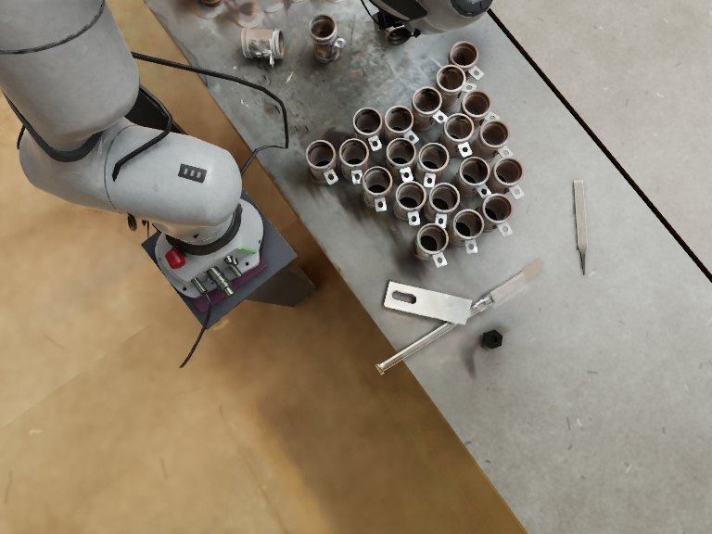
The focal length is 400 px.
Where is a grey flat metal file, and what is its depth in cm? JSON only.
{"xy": [580, 206], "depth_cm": 82.0}
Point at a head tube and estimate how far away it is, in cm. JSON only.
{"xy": [442, 235], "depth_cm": 75.1}
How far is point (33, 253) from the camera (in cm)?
180.2
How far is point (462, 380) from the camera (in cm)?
78.8
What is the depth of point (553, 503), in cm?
75.5
